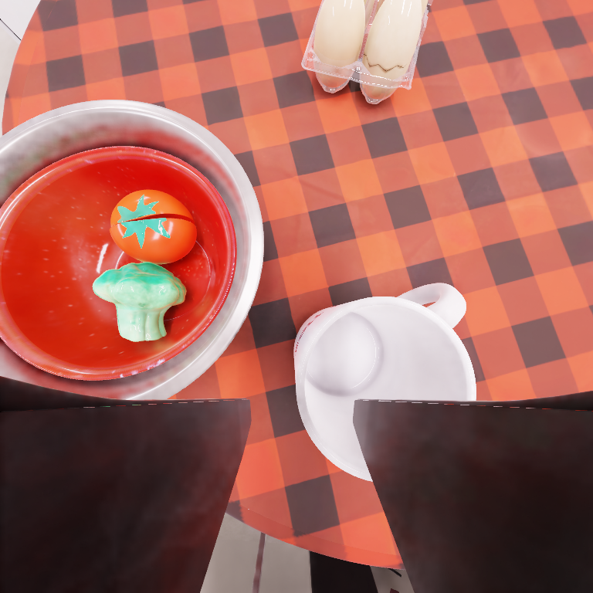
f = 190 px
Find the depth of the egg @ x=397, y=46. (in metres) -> I'd estimate 0.162 metres.
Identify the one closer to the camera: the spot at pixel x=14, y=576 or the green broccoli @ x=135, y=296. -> The spot at pixel x=14, y=576 is the nearer one.
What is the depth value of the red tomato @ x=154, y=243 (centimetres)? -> That's 14.8 centimetres.
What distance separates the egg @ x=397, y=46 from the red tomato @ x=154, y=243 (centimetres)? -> Estimated: 25.6 centimetres.
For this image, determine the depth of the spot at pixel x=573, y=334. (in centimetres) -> The camera is 18.6 centimetres from the spot at pixel x=573, y=334.
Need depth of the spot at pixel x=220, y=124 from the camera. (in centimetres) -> I'd say 20.9 centimetres.
